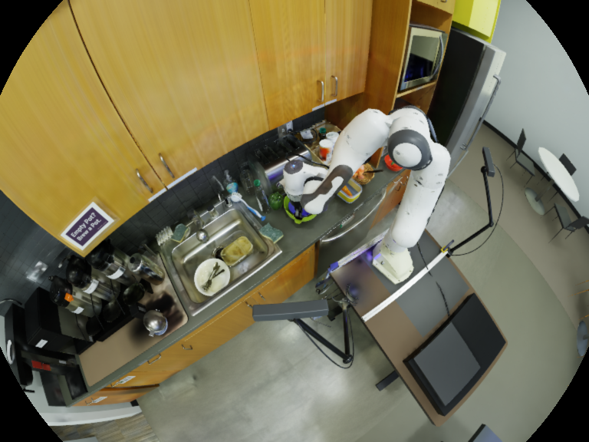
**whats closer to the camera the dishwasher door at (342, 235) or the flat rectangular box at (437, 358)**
flat rectangular box

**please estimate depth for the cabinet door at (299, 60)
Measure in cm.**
66

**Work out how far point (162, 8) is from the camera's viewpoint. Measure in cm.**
29

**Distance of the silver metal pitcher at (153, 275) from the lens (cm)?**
85

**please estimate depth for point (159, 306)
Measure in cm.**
93

